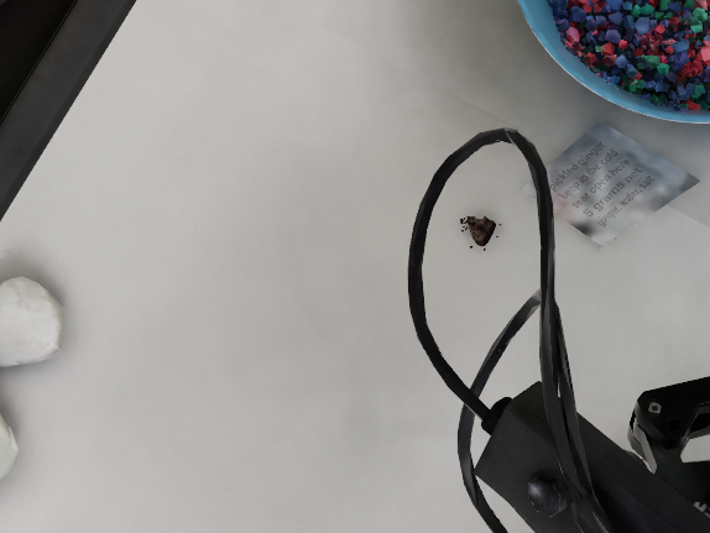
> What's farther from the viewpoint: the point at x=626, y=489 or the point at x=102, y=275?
point at x=102, y=275
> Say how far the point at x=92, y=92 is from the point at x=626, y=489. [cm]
51
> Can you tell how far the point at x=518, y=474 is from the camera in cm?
154
